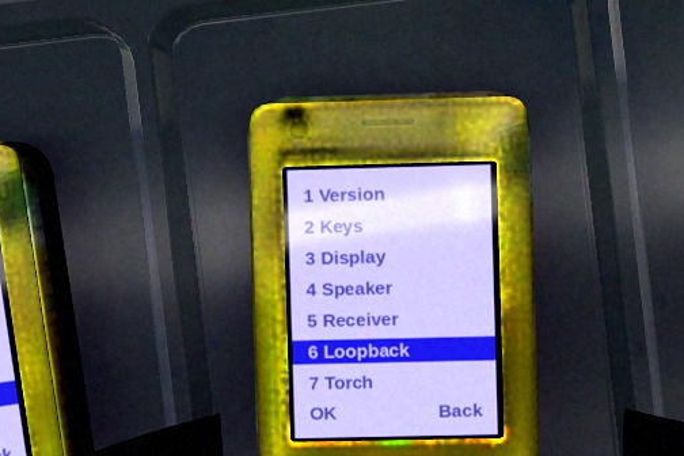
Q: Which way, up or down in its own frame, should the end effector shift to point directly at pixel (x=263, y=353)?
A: up
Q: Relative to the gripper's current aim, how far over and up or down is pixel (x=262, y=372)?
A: 3.0 cm left, 0.7 cm up
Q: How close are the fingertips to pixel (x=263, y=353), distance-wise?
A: 3.9 cm
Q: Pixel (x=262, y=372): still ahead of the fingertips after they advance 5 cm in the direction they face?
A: no
